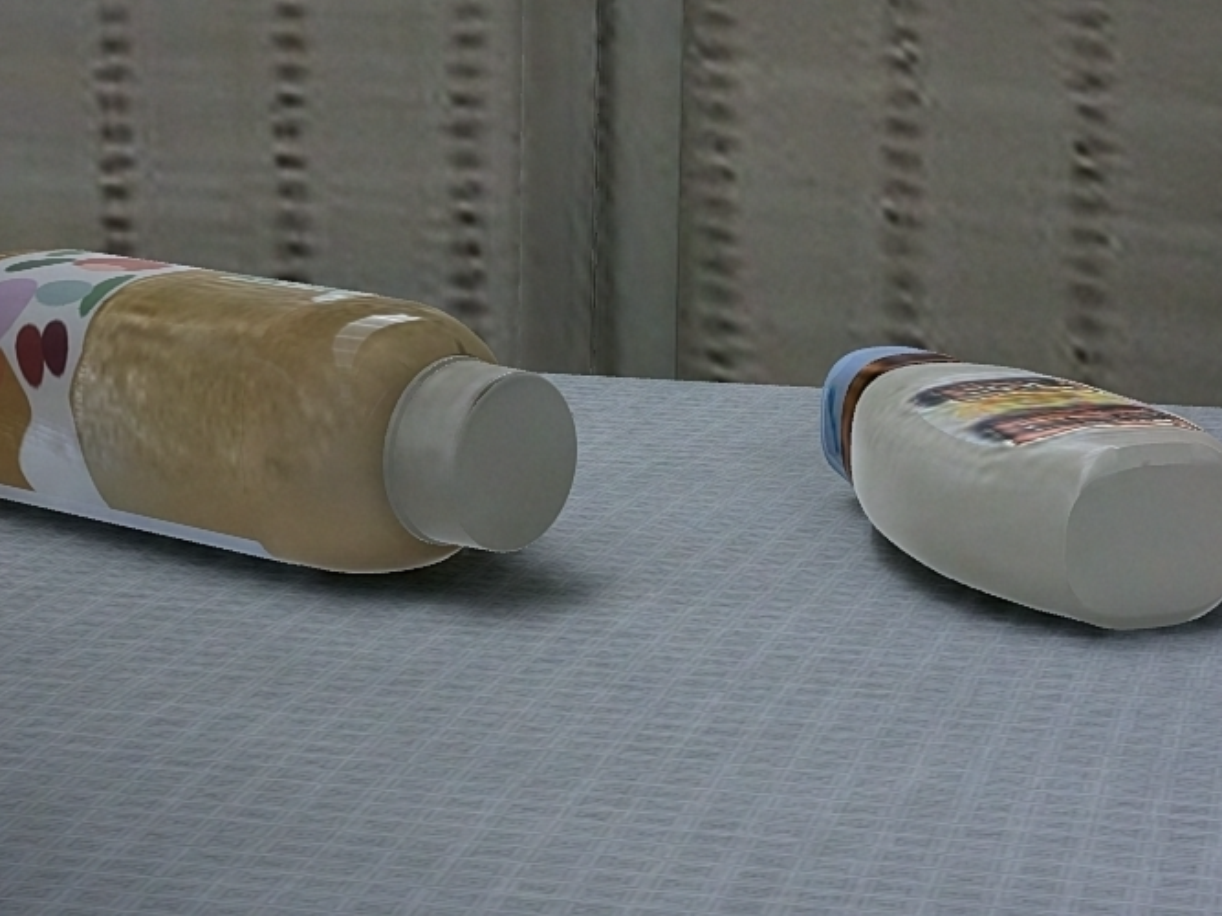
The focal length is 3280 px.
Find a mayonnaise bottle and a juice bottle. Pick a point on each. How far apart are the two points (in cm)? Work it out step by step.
Mayonnaise bottle: pixel (1091, 502), depth: about 68.6 cm
Juice bottle: pixel (273, 449), depth: about 71.7 cm
Offset in the image plane: about 17.6 cm
Depth offset = 71.7 - 68.6 = 3.1 cm
Straight-line distance = sqrt(offset in the image plane^2 + depth offset^2) = sqrt(17.6^2 + 3.1^2) = 17.9 cm
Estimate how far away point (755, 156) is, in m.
1.134
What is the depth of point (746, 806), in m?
0.575
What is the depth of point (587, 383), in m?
0.978
